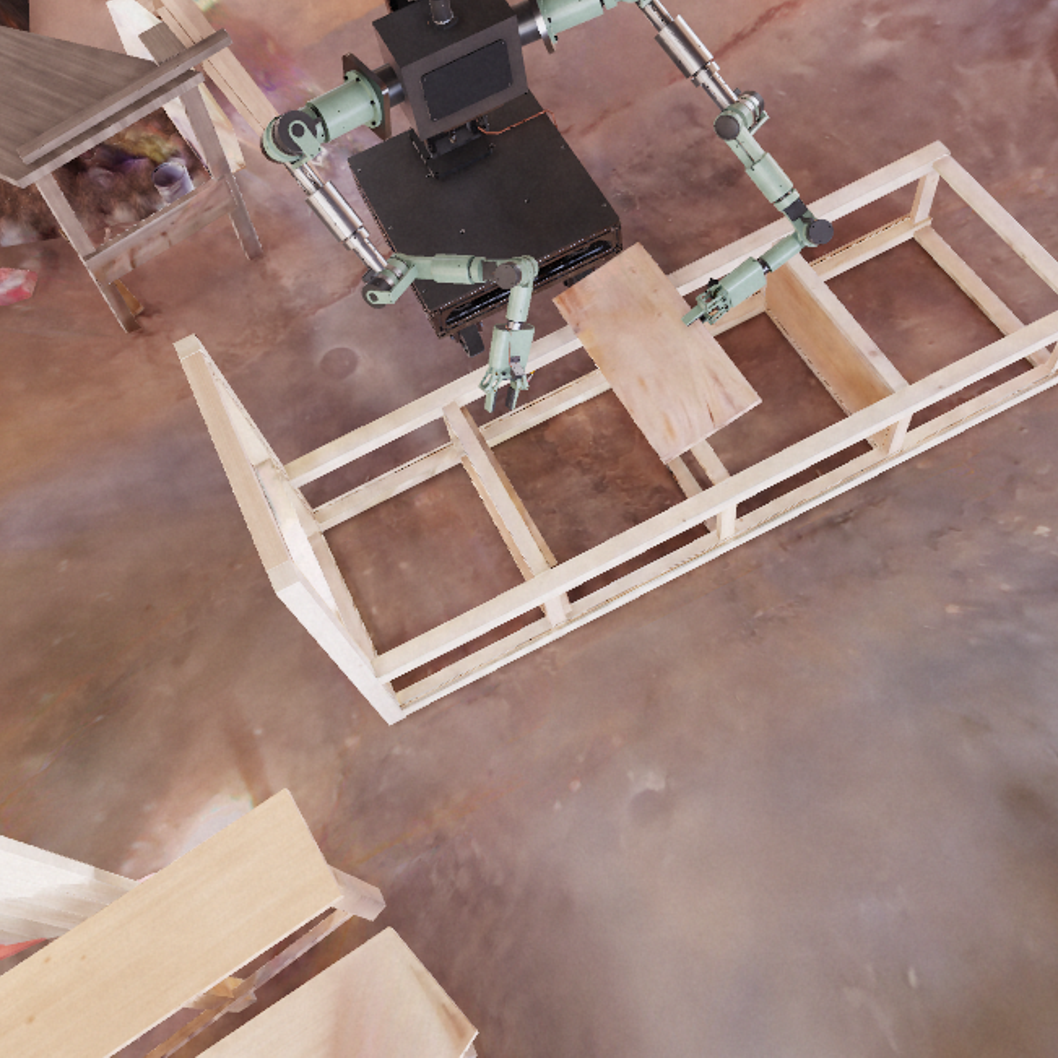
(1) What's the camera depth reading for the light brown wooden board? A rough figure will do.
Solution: About 259 centimeters.
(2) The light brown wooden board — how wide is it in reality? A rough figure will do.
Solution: About 25 centimeters.
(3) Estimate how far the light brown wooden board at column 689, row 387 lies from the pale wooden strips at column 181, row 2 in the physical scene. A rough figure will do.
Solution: About 150 centimeters.
